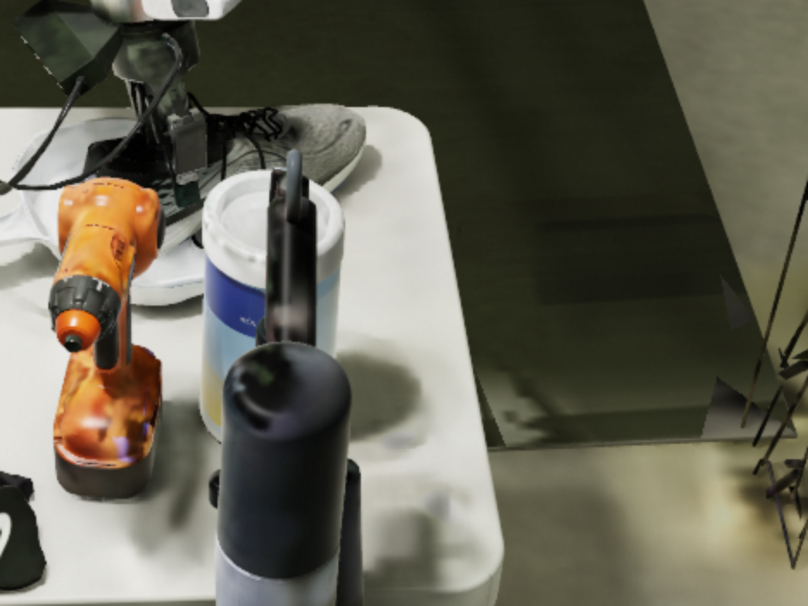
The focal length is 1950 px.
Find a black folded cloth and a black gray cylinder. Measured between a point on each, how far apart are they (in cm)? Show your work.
Black folded cloth: pixel (2, 520), depth ≈ 147.1 cm
Black gray cylinder: pixel (280, 560), depth ≈ 125.7 cm
Offset in the image plane ≈ 21.3 cm
Depth offset = 147.1 − 125.7 = 21.4 cm
Distance = √(offset in the image plane² + depth offset²) = √(21.3² + 21.4²) = 30.2 cm
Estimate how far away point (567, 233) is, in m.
3.126
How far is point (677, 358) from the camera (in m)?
2.922
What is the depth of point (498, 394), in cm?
284.6
